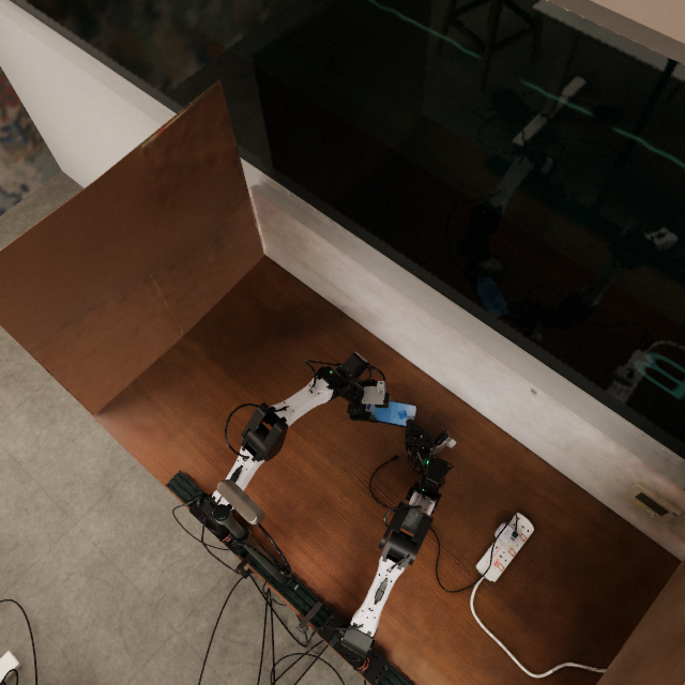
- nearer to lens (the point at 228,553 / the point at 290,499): the point at 290,499
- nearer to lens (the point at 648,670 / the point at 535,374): the point at 648,670
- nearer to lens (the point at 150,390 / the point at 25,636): the point at 150,390
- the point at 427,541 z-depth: 1.85 m
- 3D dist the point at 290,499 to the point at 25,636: 1.34 m
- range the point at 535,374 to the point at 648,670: 0.71 m
